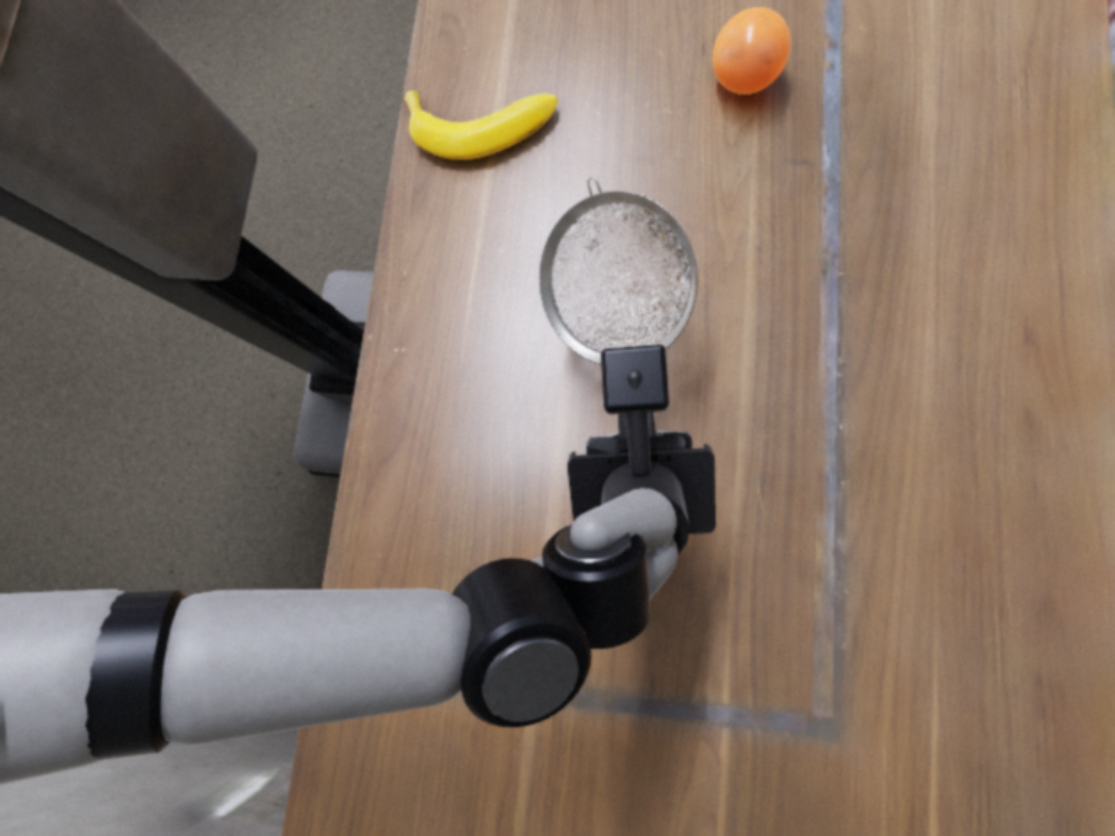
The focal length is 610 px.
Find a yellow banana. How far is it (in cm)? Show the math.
Location: (472, 144)
Edges: (409, 125), (541, 126)
Size in the image = √((541 - 409)² + (126 - 125)²) = 132 px
True size ≈ 14.1 cm
Distance from the camera = focal length × true size / size in the image = 610 × 14.1 / 132 = 65.2 cm
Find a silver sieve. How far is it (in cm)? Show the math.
Location: (565, 227)
Edges: (579, 355), (656, 202)
Size in the image = √((656 - 579)² + (355 - 202)²) = 171 px
True size ≈ 14.2 cm
Distance from the camera = focal length × true size / size in the image = 610 × 14.2 / 171 = 50.7 cm
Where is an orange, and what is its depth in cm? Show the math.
Location: (758, 57)
Edges: (718, 34), (783, 66)
Size in the image = √((783 - 718)² + (66 - 34)²) = 72 px
True size ≈ 7.2 cm
Distance from the camera = focal length × true size / size in the image = 610 × 7.2 / 72 = 61.0 cm
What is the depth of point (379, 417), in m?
0.63
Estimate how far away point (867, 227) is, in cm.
61.0
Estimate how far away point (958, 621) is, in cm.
53.6
